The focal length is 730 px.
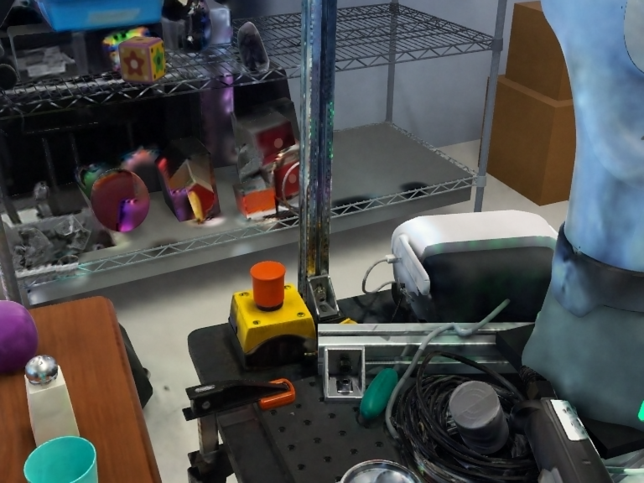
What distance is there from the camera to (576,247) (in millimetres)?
603

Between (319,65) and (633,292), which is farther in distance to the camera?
(319,65)

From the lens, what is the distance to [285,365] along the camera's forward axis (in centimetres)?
79.2

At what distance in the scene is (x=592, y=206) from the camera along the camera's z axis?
57.6cm

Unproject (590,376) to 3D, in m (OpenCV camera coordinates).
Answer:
(0.227, 0.114, 0.621)

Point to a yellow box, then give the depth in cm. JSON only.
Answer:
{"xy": [283, 331], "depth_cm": 77.0}

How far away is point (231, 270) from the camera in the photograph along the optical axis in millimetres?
2298

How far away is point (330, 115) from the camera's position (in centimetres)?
79.3

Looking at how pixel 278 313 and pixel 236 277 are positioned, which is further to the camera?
pixel 236 277

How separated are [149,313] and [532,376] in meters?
1.602

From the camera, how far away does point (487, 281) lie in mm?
811

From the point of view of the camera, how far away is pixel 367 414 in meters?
0.686

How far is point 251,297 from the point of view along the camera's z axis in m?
0.805

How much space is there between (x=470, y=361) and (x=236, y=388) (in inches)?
8.86

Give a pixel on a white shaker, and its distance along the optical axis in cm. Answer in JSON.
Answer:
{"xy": [42, 395], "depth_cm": 59.7}

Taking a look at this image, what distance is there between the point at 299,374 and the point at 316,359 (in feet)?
0.103

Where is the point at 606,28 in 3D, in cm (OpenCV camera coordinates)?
(20.6, -15.4, 53.1)

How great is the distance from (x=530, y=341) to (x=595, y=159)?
20.4cm

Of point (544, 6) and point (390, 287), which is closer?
point (544, 6)
